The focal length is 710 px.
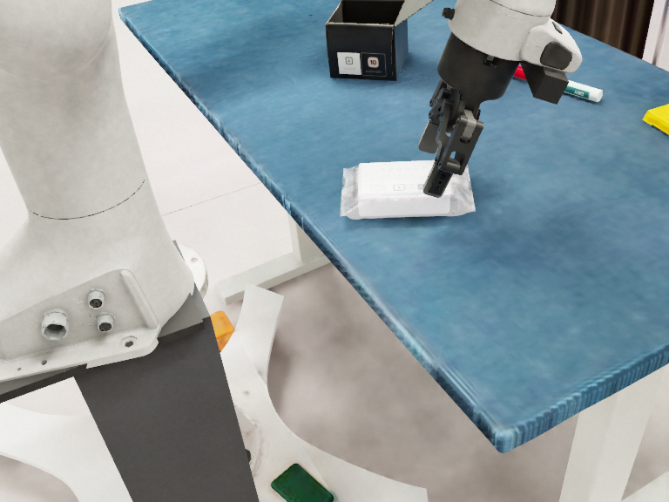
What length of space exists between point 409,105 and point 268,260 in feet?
3.149

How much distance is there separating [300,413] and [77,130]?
1.046 meters

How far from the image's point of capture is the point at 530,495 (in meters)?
1.311

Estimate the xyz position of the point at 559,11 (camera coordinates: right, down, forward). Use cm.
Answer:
(51.2, -54.3, 160.9)

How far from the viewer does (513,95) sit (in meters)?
1.005

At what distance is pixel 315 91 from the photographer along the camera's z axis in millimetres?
1062

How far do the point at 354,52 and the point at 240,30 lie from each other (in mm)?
307

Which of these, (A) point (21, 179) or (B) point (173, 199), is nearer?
(A) point (21, 179)

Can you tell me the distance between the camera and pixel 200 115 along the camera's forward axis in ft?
8.354

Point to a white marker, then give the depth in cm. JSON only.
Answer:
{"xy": [587, 90], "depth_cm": 96.8}

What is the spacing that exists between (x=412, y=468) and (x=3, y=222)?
1458 mm

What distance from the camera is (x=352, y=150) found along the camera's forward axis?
92.5 centimetres

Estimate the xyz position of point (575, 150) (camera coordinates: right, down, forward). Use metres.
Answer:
(0.301, -0.126, 0.885)

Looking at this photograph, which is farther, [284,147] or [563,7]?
[563,7]

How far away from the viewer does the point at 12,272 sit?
637 millimetres

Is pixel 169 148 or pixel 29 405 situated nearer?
pixel 29 405

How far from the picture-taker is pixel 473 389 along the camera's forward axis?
0.611 m

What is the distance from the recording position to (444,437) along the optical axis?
56.02 inches
